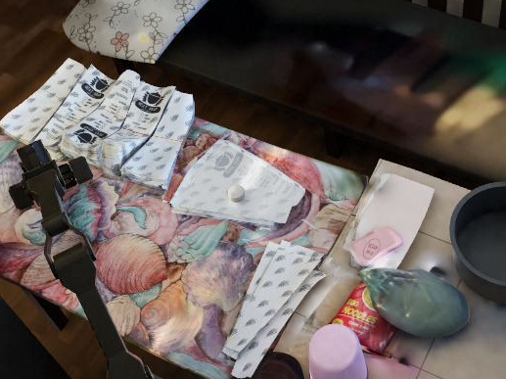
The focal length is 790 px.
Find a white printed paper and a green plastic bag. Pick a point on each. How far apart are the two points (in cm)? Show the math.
White printed paper: at (288, 264), depth ≈ 179.3 cm
Green plastic bag: at (410, 311), depth ≈ 165.4 cm
Difference across the image ≈ 27.6 cm
Depth difference = 179.3 − 165.4 = 13.9 cm
Straight-line distance = √(difference across the image² + depth difference²) = √(27.6² + 13.9²) = 30.9 cm
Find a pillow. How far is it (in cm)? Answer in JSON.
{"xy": [130, 17], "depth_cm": 279.0}
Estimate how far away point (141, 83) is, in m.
2.145
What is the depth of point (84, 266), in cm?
154.9
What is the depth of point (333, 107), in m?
2.620
